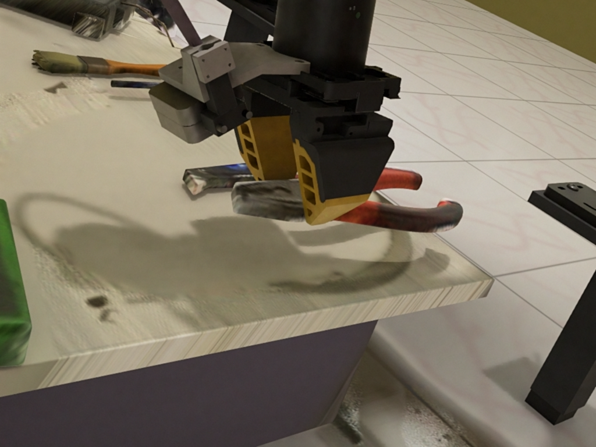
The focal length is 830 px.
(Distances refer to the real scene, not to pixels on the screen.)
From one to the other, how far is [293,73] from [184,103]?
0.063 metres

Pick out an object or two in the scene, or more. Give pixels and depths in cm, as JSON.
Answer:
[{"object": "orange handled paint brush", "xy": [61, 66], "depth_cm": 69.6}, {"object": "orange handled pliers", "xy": [410, 217], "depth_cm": 55.8}]

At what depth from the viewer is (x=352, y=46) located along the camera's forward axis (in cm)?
47.2

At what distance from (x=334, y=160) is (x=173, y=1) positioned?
125 millimetres

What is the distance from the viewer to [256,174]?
542mm

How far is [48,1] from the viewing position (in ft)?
2.649

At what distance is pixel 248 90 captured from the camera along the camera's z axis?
20.09 inches

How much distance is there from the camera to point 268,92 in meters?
0.484

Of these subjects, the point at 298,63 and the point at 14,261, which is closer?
the point at 14,261

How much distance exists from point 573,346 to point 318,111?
1.508ft

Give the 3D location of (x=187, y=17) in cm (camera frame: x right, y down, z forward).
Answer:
(-5.7, -10.5, 42.1)

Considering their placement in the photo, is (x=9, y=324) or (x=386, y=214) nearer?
(x=9, y=324)

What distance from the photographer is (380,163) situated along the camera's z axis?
49.6 cm

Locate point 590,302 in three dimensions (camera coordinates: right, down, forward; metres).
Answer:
(0.276, 0.075, 0.779)

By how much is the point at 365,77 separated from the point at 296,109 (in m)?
0.043

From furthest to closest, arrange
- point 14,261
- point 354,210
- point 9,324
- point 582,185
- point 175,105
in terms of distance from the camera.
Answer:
point 582,185
point 354,210
point 175,105
point 14,261
point 9,324

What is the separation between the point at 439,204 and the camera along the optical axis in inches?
24.08

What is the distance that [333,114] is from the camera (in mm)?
463
